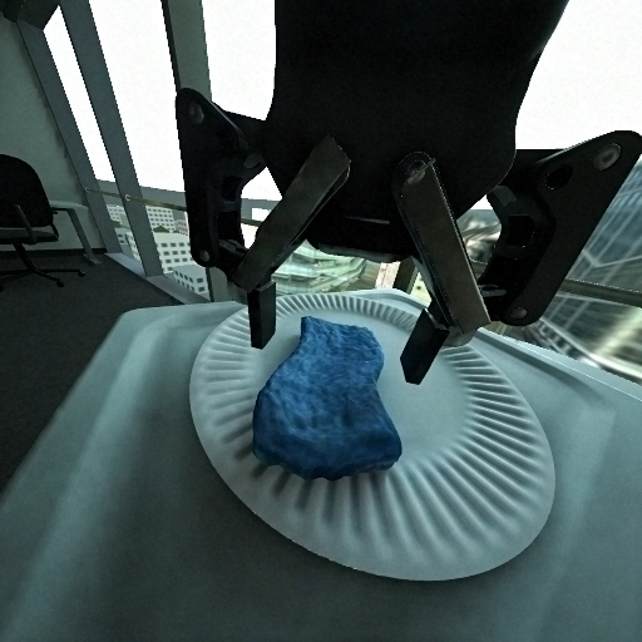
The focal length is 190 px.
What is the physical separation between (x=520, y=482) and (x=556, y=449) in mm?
53

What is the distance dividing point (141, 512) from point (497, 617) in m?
0.118

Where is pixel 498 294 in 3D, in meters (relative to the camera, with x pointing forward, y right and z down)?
(0.080, 0.075, -0.011)

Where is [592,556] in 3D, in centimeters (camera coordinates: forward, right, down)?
(6.8, 9.7, 8.4)

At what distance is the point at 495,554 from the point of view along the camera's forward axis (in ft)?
0.202

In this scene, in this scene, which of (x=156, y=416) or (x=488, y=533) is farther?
(x=156, y=416)

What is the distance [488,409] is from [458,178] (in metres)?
0.133

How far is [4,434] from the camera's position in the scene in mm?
830

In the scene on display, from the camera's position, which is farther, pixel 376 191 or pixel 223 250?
pixel 223 250

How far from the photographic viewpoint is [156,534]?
6.3 centimetres

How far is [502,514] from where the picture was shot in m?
0.072

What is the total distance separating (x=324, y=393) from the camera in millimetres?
96

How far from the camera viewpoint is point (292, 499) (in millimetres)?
67

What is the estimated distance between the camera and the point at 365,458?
0.075 meters

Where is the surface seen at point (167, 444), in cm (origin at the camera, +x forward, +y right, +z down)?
(8.6, -6.9, 5.6)

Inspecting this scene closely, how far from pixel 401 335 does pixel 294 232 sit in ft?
0.544

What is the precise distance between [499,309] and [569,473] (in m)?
0.099

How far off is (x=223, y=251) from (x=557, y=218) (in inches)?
4.88

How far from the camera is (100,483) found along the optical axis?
0.233ft

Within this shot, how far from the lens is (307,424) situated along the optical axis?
79mm
